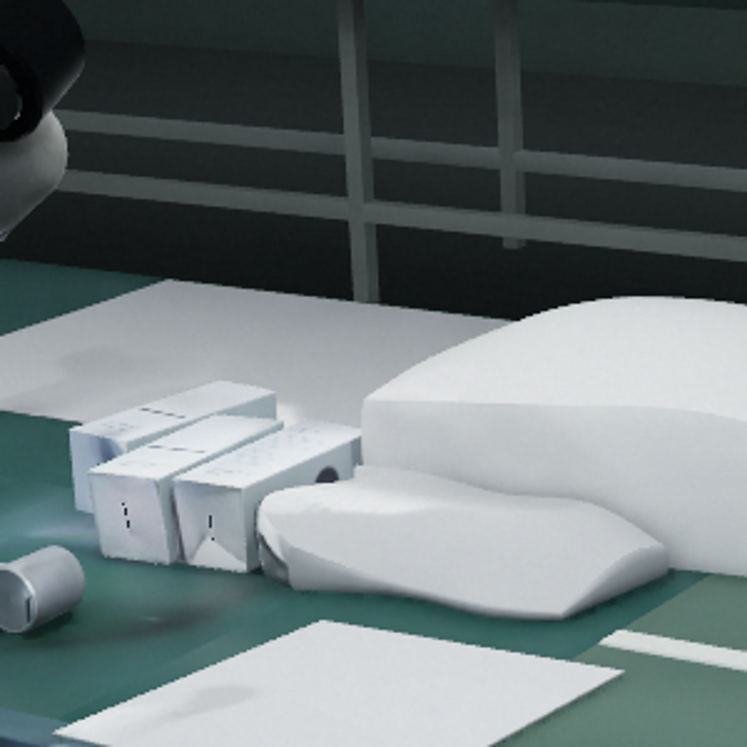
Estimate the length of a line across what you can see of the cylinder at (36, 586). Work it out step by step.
Real size ≈ 5.1 cm
Edge pixels: (26, 555), (48, 619)
Size in the image = √((48 − 26)² + (619 − 555)²) = 68 px
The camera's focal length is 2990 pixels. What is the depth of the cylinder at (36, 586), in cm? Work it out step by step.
Distance from the camera = focal length × real size ÷ size in the image = 2990 × 5.1 ÷ 68 = 224.2 cm
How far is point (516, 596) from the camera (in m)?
2.239
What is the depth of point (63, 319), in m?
3.151
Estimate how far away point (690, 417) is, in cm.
229.3
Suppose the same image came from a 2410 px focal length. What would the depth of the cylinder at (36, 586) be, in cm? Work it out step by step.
Distance from the camera = focal length × real size ÷ size in the image = 2410 × 5.1 ÷ 68 = 180.8 cm
